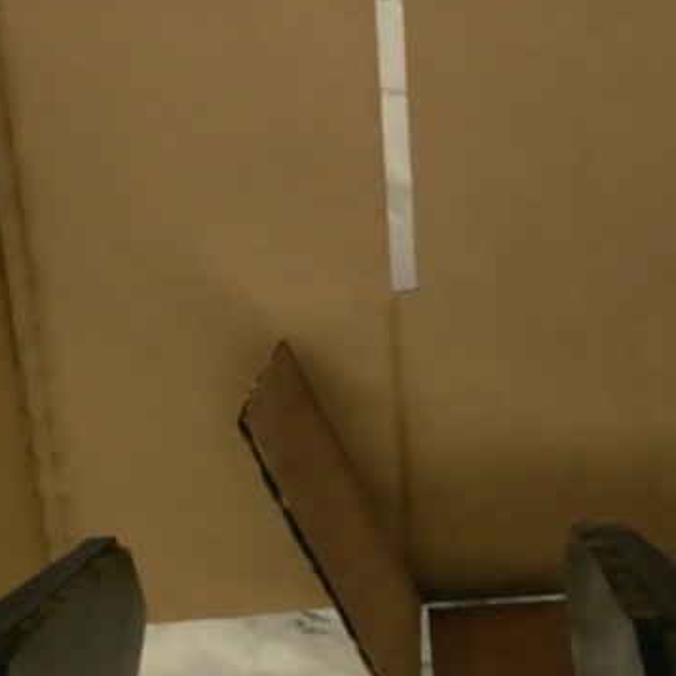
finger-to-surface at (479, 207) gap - 8.6cm
